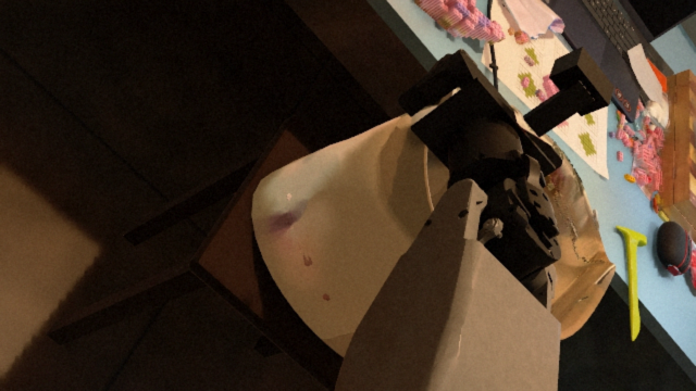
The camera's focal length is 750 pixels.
**What distance separates the crumpled pink paper at column 534, row 26 from the camera?**
The camera is separated from the crumpled pink paper at column 534, row 26 by 103.3 centimeters.

**What distance separates the yellow green hammer at column 631, row 243 from the camera?**
The camera is separated from the yellow green hammer at column 631, row 243 by 104.3 centimeters.

**What distance separates the spot at pixel column 376, row 319 from the camera?**
The camera is separated from the spot at pixel column 376, row 319 by 43.9 centimeters.

